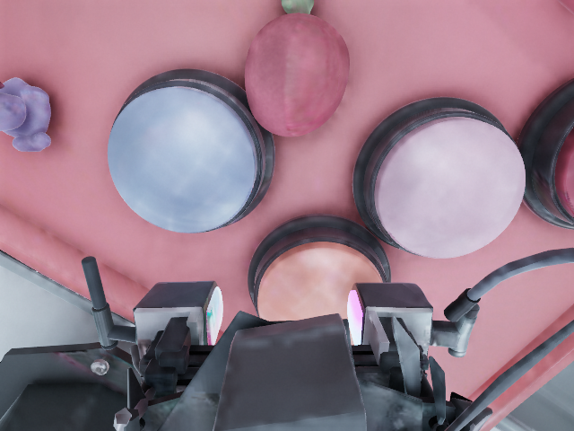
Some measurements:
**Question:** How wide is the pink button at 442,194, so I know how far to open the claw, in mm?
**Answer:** approximately 83 millimeters

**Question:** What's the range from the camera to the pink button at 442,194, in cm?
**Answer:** approximately 17.5 centimeters

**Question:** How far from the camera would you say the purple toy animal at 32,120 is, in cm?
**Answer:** approximately 19.0 centimeters

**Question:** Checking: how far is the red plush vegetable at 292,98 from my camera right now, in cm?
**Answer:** approximately 15.8 centimeters

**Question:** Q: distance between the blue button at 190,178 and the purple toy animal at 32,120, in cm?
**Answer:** approximately 9.3 centimeters

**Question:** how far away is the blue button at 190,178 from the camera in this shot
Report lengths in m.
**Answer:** approximately 0.174 meters

